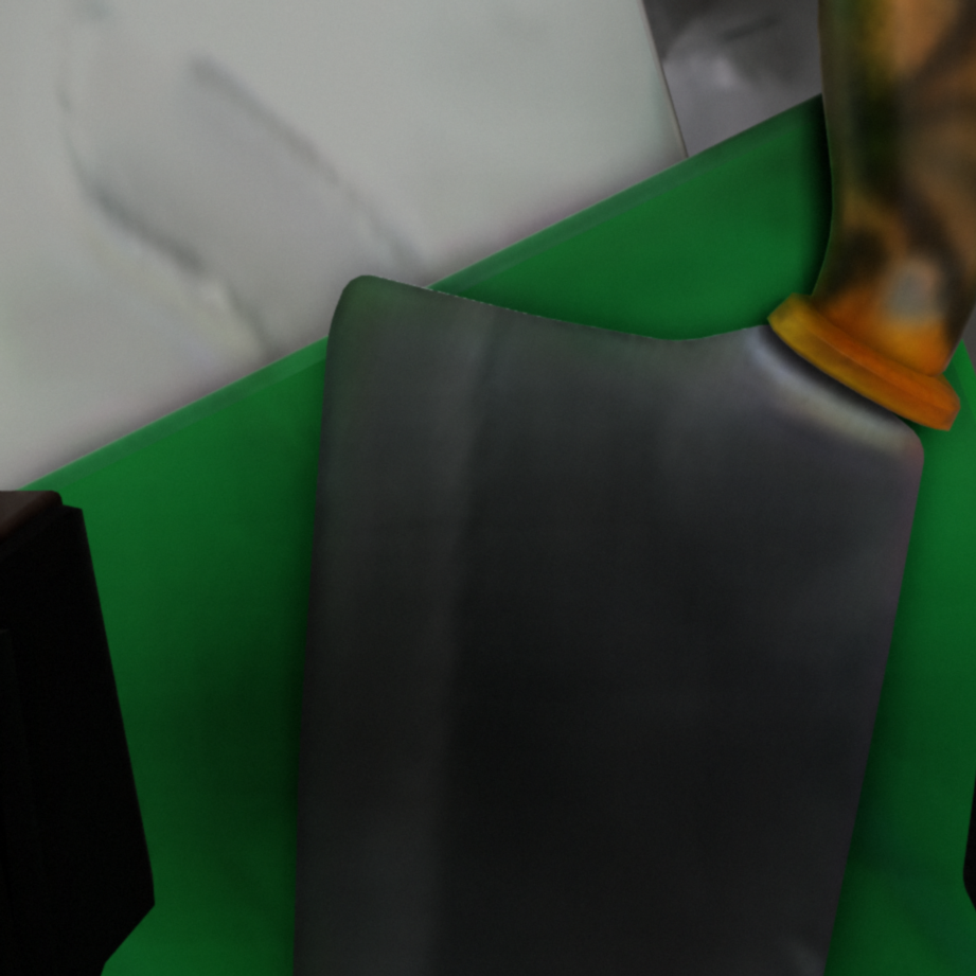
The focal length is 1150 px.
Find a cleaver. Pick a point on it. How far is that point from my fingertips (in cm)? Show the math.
Where the fingertips would meet: pixel (555, 703), depth ~ 6.9 cm
Cleaver: pixel (522, 638), depth ~ 17.6 cm
Ahead = object depth - fingertip depth = 17.6 - 6.9 = 10.7 cm
Right of the fingertips ~ -0.4 cm
Down from the fingertips ~ 0.5 cm
Straight-line distance = sqrt(ahead**2 + right**2 + down**2) = sqrt(10.7**2 + (-0.4)**2 + 0.5**2) = 10.7 cm
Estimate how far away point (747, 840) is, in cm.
18.4
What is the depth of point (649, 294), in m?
0.167
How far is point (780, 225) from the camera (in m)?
0.163
